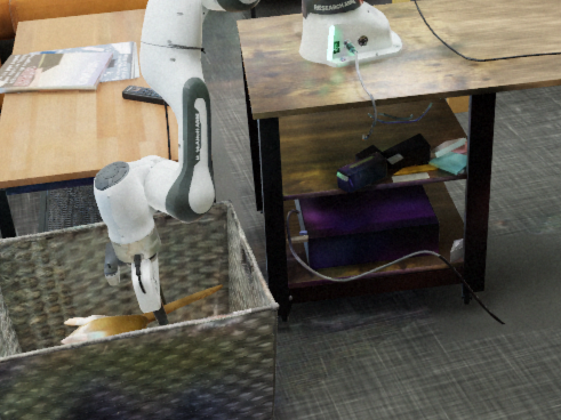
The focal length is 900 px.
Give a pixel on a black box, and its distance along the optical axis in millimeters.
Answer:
(422, 154), 1956 millimeters

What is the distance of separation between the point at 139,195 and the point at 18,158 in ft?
1.268

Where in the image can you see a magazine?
(72,67)

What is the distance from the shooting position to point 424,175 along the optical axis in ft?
6.318

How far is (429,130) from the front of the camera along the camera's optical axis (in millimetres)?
2093

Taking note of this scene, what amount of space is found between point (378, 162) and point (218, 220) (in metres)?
0.359

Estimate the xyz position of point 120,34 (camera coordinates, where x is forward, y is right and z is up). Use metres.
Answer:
(2.434, -0.432, 0.474)

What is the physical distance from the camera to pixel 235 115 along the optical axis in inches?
120.40

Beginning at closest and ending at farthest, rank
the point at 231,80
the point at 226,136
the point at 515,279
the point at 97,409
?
the point at 97,409
the point at 515,279
the point at 226,136
the point at 231,80

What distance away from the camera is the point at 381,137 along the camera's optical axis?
6.835 ft

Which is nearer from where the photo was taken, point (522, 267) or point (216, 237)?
point (216, 237)

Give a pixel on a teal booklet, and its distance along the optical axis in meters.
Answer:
[447,163], 1.943 meters

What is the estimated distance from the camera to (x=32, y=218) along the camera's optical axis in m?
2.565

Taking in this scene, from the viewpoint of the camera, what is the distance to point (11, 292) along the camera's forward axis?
1873mm

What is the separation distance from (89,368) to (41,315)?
15.70 inches

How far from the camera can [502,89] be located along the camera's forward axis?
1.799 metres

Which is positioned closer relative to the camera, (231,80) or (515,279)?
(515,279)

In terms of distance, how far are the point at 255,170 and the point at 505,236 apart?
2.242 ft

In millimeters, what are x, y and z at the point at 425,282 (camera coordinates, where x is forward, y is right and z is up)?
(2068, 331, -166)

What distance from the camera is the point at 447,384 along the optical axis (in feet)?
6.364
